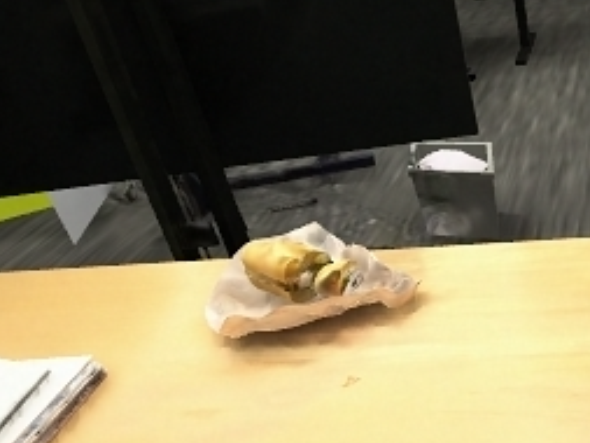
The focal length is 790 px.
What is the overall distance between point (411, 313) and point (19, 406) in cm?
41.9

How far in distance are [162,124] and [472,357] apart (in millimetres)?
1331

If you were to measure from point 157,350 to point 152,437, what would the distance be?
0.540ft

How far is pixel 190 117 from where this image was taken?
1.850m

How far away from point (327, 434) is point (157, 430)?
188 mm

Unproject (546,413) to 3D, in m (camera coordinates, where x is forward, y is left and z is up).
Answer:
(0.684, -0.226, -0.175)

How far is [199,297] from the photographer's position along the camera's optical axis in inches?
42.48

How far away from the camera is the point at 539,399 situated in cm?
70.3

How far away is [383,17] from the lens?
1695 mm

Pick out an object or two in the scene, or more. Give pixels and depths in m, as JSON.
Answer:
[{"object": "white sandwich wrapper", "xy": [236, 306], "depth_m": 1.008}]

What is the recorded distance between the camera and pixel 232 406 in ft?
2.756

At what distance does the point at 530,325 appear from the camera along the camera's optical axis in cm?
81.0

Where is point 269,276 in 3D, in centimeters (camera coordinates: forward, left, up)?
(98.5, 2.7, -6.7)

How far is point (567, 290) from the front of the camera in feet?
2.778

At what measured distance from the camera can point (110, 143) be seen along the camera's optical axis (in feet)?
6.709
